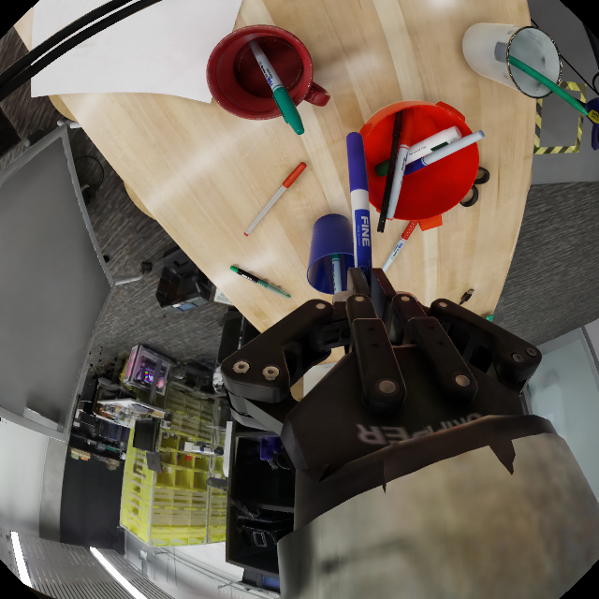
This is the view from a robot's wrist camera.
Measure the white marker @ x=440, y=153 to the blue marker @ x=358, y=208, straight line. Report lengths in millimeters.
166 millimetres.

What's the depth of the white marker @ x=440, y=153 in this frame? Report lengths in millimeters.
234 millimetres.

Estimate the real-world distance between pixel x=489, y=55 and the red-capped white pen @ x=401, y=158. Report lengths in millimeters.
156 millimetres.

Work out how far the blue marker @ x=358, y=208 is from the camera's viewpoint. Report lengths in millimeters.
162 millimetres.

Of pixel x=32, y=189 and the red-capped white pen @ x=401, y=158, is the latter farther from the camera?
Nope.

